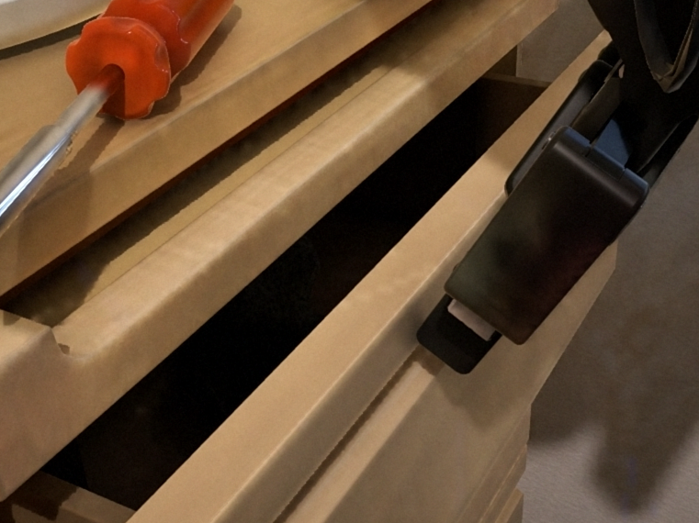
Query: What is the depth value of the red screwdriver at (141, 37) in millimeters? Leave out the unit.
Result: 286
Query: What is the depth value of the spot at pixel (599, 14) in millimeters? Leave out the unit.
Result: 273
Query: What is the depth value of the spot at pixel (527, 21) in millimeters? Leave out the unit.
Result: 490
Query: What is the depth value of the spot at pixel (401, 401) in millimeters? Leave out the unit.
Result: 349
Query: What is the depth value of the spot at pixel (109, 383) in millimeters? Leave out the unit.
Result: 272
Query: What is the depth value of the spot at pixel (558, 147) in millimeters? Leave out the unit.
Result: 253
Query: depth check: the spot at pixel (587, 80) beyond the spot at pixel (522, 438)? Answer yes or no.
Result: no
